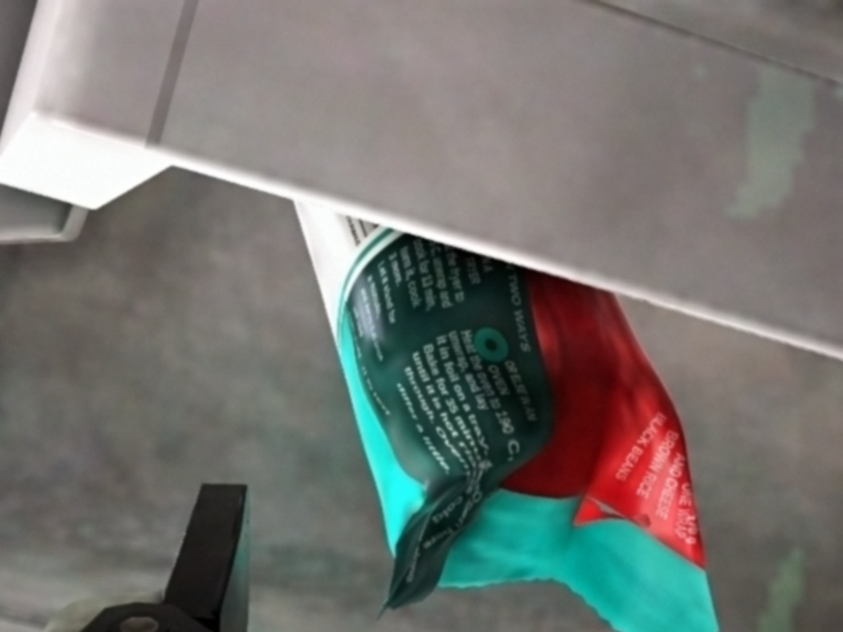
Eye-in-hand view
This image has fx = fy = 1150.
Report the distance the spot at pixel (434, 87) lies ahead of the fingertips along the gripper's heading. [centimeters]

~2.8 centimeters

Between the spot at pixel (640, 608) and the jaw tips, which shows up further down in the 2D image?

The spot at pixel (640, 608)

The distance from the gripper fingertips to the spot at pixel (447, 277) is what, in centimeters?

~4.8 centimeters

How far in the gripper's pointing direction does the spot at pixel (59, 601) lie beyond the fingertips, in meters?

~0.067 meters

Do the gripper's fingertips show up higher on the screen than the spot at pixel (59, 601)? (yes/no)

Yes

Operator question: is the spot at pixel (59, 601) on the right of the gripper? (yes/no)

No

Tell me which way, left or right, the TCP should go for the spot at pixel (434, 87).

Left

